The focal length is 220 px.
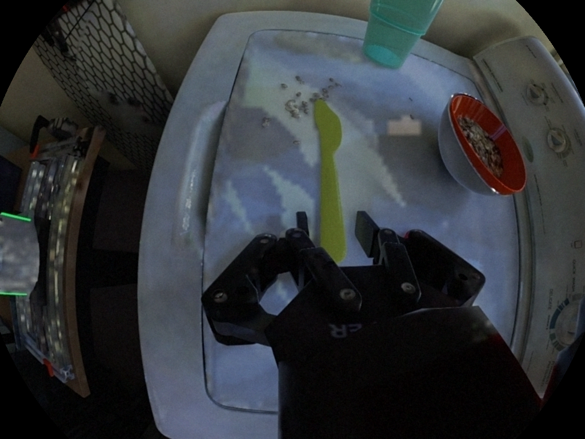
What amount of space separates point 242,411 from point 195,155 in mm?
276

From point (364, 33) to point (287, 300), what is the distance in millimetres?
422

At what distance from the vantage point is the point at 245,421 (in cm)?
15.3

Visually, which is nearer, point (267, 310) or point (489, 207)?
point (267, 310)

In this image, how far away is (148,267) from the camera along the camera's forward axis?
0.180 meters

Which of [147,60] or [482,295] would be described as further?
[147,60]

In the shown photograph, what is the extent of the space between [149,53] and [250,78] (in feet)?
1.491

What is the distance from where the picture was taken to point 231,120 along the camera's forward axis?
0.693ft

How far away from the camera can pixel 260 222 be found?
188 millimetres

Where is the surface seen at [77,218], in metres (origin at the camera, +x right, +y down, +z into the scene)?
(-0.428, -0.003, 0.277)

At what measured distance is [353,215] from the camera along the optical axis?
0.188 m

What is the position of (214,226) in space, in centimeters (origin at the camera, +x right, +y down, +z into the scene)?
(-7.2, 0.7, 19.0)

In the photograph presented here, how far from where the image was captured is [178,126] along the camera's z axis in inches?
8.29

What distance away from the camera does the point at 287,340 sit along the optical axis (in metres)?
0.062

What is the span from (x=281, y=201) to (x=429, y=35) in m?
0.532

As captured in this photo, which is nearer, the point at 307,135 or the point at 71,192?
the point at 307,135

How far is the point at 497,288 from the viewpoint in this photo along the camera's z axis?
18.3 centimetres
